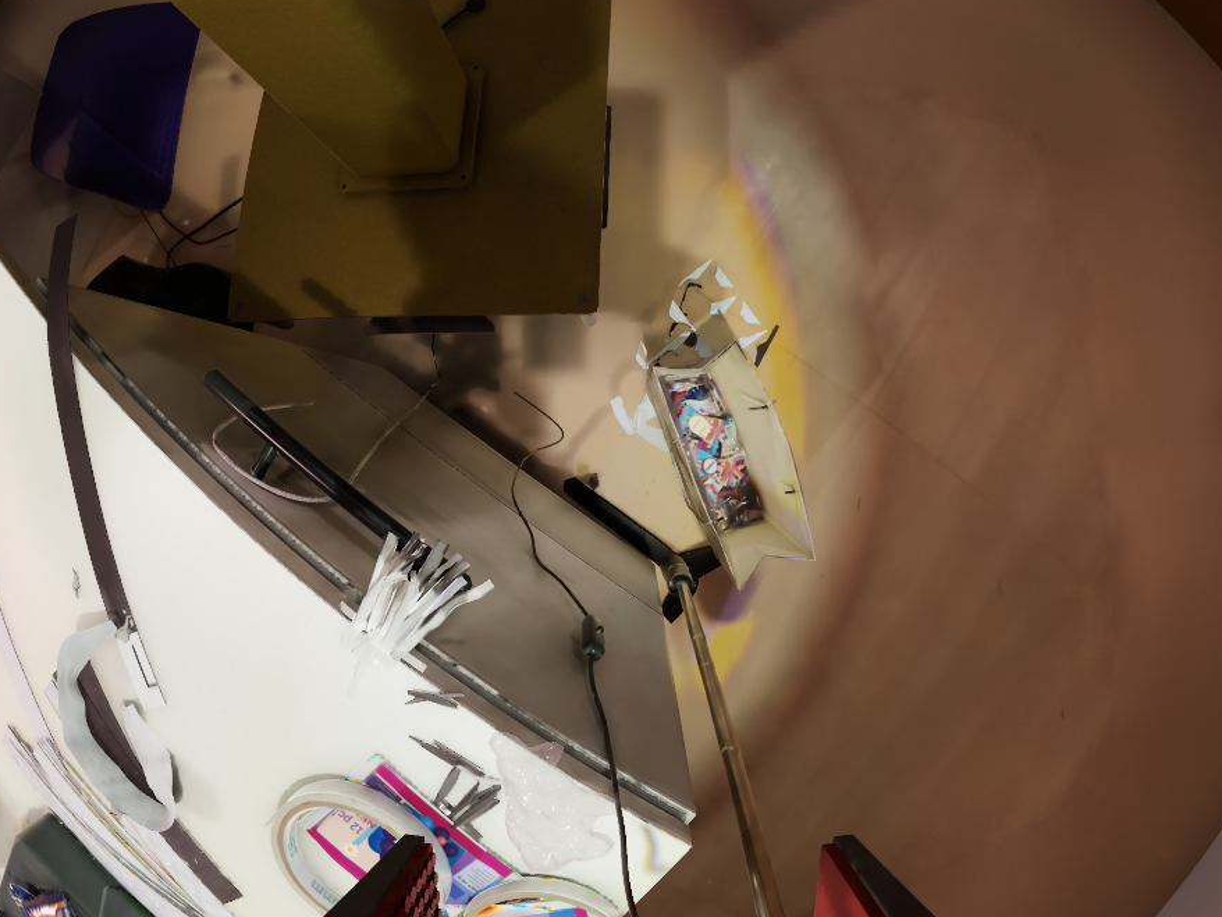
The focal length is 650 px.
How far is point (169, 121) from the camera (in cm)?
100.9
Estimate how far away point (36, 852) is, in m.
0.23
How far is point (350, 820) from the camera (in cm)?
26.2
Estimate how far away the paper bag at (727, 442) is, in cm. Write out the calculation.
Real size ≈ 24.2 cm
Endpoints: (700, 359), (765, 556)
Size in the image = √((765 − 700)² + (556 − 359)²) = 207 px
Distance = focal length × real size ÷ size in the image = 650 × 24.2 ÷ 207 = 76.0 cm
